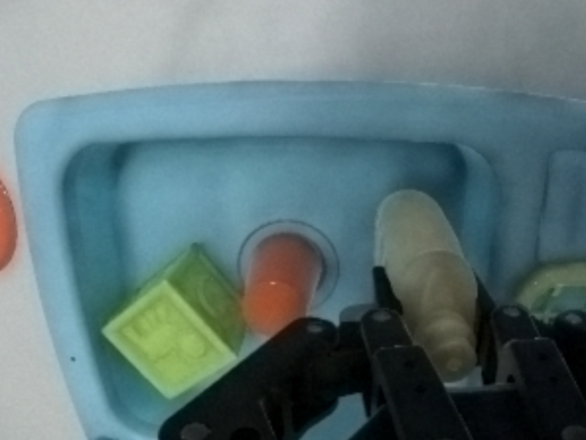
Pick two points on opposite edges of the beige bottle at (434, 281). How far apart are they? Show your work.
True size: about 2.4 cm
Edges: (400, 299), (469, 265)
Size in pixels = sqrt((469 - 400)^2 + (299 - 265)^2) = 77 px
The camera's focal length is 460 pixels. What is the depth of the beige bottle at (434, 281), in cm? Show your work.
Distance = focal length * true size / size in pixels = 460 * 2.4 / 77 = 14.3 cm
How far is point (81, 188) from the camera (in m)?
0.200
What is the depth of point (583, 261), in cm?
18.8
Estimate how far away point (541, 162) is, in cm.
17.5
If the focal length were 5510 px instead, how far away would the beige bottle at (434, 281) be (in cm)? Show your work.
Distance = focal length * true size / size in pixels = 5510 * 2.4 / 77 = 171.7 cm
